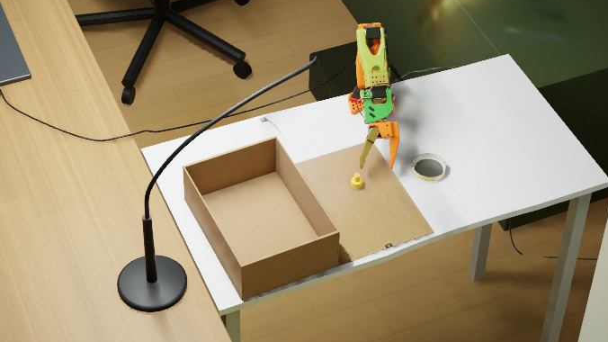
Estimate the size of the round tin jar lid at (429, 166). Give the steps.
Actual span ≈ 7.3 cm
Edges: (413, 166), (445, 166)
Apparent span = 445 − 413 = 32 px
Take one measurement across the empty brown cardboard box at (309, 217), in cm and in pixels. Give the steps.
Actual span ≈ 27.8 cm
Edges: (285, 149), (328, 269)
Apparent span = √((328 − 285)² + (269 − 149)²) = 127 px
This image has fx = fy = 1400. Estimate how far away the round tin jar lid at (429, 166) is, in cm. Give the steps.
Distance from the camera = focal length × actual span / apparent span = 1400 × 7.3 / 32 = 319.4 cm
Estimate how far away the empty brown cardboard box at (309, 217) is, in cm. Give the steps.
Distance from the camera = focal length × actual span / apparent span = 1400 × 27.8 / 127 = 306.5 cm
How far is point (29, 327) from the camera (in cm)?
271.9
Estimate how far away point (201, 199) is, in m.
2.851
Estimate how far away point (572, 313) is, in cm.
373.7
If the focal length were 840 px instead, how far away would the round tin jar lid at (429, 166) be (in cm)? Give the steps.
Distance from the camera = focal length × actual span / apparent span = 840 × 7.3 / 32 = 191.6 cm
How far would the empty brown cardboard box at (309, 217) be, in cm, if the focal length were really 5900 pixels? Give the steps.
Distance from the camera = focal length × actual span / apparent span = 5900 × 27.8 / 127 = 1291.5 cm
